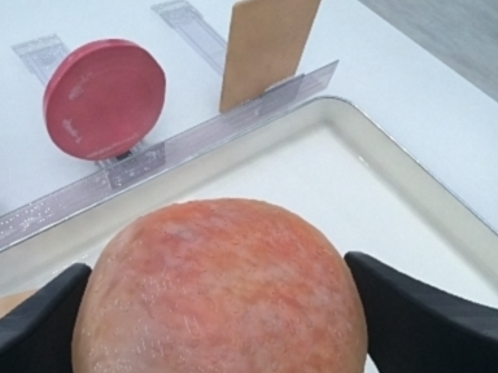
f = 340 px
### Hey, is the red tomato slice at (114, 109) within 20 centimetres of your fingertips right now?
yes

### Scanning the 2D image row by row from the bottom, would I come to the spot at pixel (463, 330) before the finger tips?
yes

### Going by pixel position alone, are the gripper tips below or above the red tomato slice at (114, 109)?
below

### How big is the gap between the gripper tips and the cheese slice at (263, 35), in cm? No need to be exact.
20

